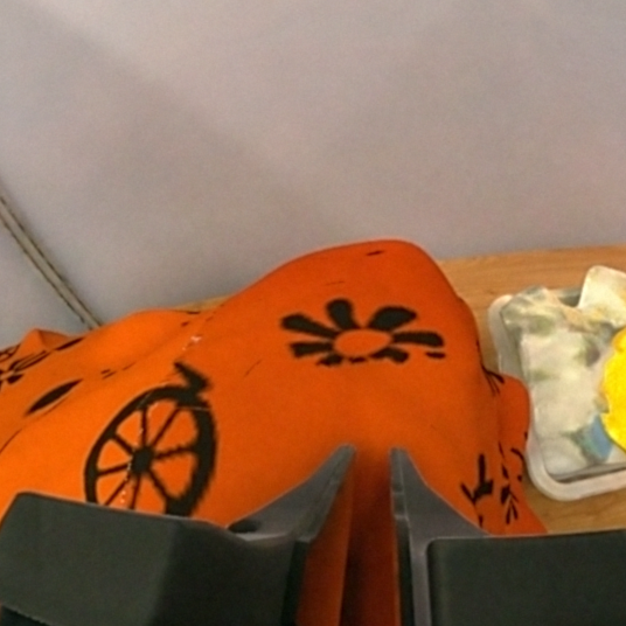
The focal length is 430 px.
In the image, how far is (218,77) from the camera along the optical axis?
49.0 cm

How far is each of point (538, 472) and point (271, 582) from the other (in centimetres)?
37.6

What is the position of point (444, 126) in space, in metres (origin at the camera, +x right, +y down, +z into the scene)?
(0.168, -0.261, 0.531)

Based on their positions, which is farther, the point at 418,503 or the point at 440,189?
the point at 440,189

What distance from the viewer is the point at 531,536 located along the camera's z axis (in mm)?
28

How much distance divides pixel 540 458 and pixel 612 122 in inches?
19.78

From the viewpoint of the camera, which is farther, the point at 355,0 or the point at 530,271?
the point at 530,271

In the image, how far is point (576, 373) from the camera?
35.9 centimetres

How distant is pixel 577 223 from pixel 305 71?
0.506 m

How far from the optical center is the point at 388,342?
196 mm

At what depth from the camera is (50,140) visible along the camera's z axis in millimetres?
535

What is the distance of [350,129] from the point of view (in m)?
0.545

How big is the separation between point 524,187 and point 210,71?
0.482 meters

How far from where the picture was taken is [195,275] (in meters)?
0.747

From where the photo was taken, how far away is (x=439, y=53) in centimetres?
45.3

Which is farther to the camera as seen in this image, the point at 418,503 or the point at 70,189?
the point at 70,189

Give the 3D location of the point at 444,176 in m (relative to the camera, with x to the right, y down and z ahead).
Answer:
(0.186, -0.206, 0.592)

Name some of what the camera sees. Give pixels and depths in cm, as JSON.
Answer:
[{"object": "white patterned cloth", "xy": [553, 361], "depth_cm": 36.6}]
